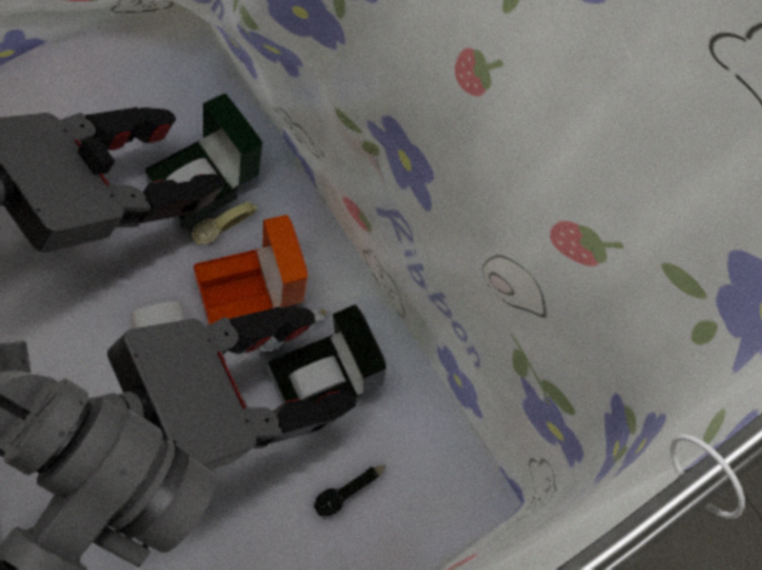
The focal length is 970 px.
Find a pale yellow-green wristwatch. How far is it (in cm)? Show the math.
Location: (206, 226)
Endpoints: (194, 240), (250, 201)
Span in the image = sqrt((250 - 194)^2 + (240 - 201)^2) = 68 px
Actual span: about 10.4 cm
Depth = focal length * actual span / span in the image = 970 * 10.4 / 68 = 148.4 cm
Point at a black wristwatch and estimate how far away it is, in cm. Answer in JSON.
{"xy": [325, 500], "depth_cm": 136.7}
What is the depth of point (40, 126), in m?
1.231
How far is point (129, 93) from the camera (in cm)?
155.2
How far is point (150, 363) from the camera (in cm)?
110.8
